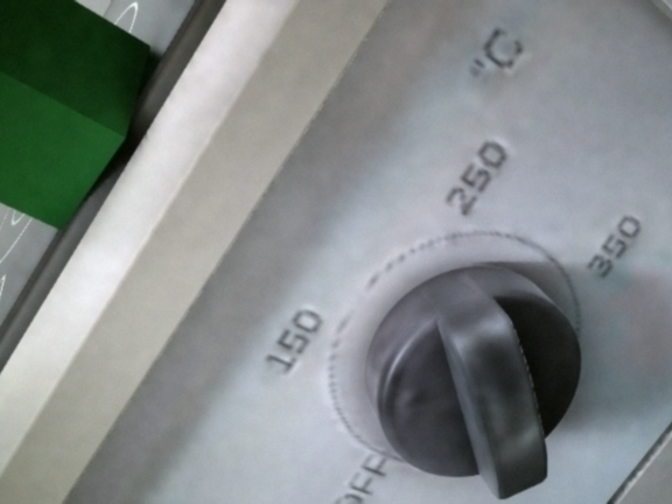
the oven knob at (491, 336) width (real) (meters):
0.041
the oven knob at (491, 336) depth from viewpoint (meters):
0.134
